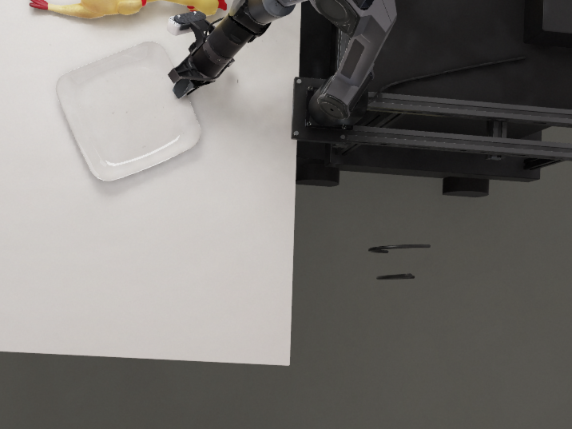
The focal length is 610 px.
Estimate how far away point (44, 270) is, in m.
1.159
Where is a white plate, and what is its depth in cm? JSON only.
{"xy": [129, 87], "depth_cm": 119.0}
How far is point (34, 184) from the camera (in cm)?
116.7
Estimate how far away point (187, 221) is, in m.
1.189
